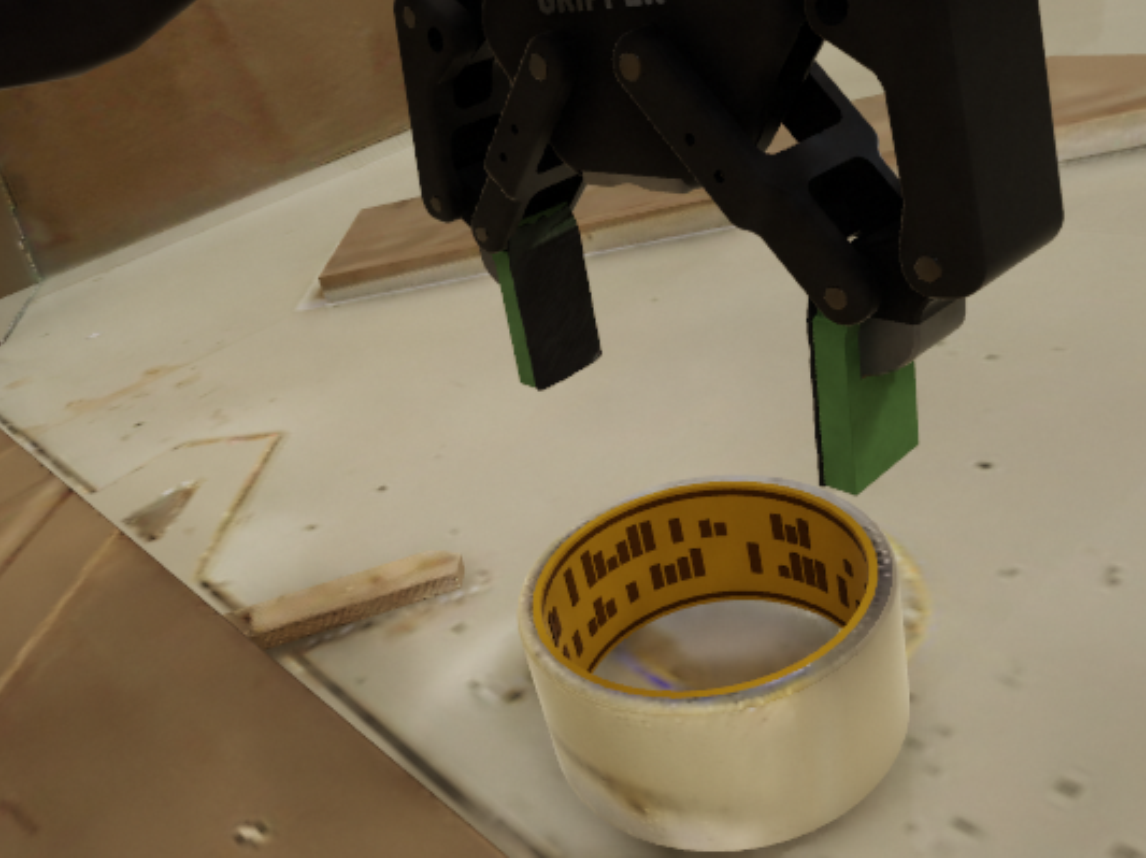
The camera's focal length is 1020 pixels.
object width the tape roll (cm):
8.0
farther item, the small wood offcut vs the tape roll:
small wood offcut
